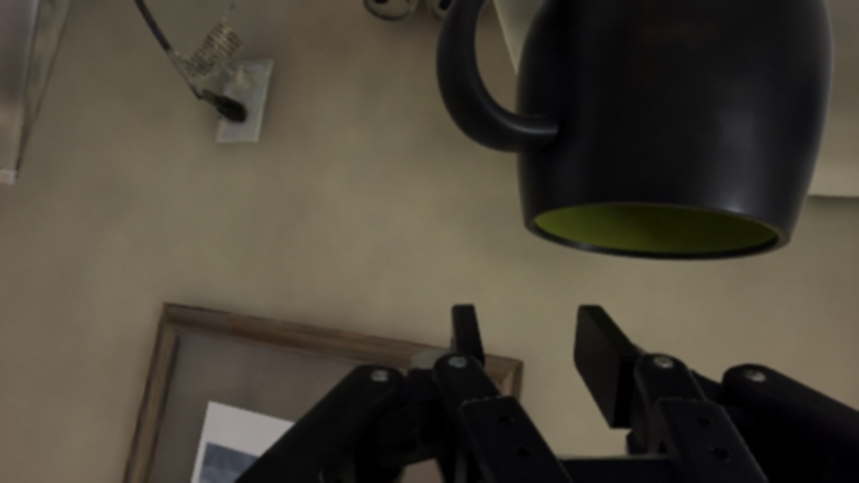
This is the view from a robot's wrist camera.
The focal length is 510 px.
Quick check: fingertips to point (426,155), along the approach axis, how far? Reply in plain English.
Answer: 0.429 metres from the fingertips.
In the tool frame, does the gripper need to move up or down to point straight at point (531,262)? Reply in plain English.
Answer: It's down.
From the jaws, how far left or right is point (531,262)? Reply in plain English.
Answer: Maybe 0.074 metres right.
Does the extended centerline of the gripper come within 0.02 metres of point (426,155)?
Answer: Nope
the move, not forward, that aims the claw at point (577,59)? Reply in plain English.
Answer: Shift it 0.015 metres right and 0.086 metres up.
